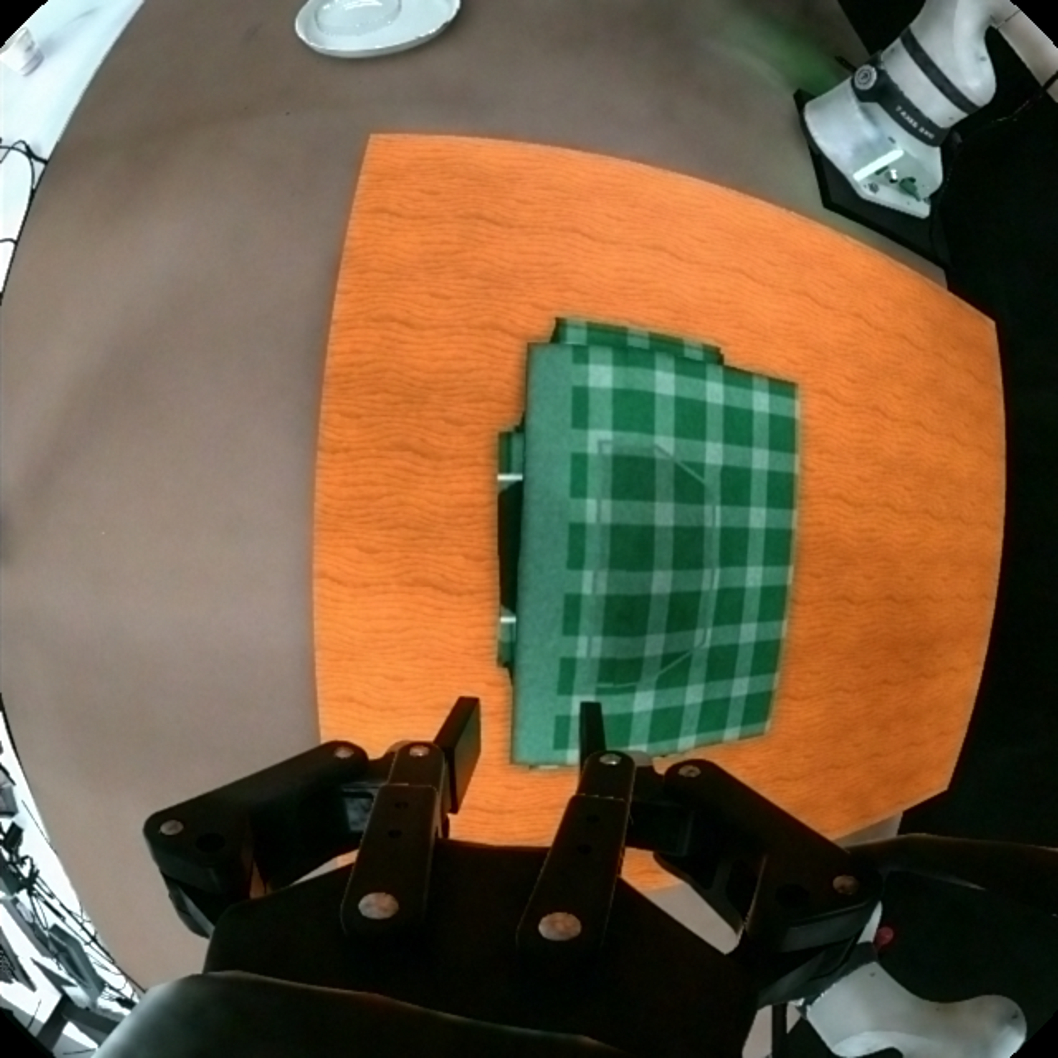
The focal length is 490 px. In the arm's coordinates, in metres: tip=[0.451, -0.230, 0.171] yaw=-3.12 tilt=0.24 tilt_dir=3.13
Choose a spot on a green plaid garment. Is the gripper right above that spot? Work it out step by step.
Green plaid garment: pixel (695, 625)
Where the gripper would land: (492, 619)
Error right in the picture ≈ 0.129 m
Error up in the picture ≈ -0.007 m
Picture right, in the arm's axes = (cos(yaw), sin(yaw)) = (cos(-3.12), sin(-3.12)) = (-1.000, -0.022)
Picture up, in the arm's axes = (-sin(yaw), cos(yaw)) = (0.022, -1.000)
Move = error right × picture right + error up × picture up = 0.129 × (-1.000, -0.022) + (-0.007) × (0.022, -1.000) = (-0.129, 0.004) m
New position = tip + move = (0.451, -0.230) + (-0.129, 0.004) = (0.322, -0.226) m
Length of the move = √((-0.129)² + 0.004²) = 0.129 m
Lined up (within 0.02 m)? 0.129 ≥ 0.02, so no
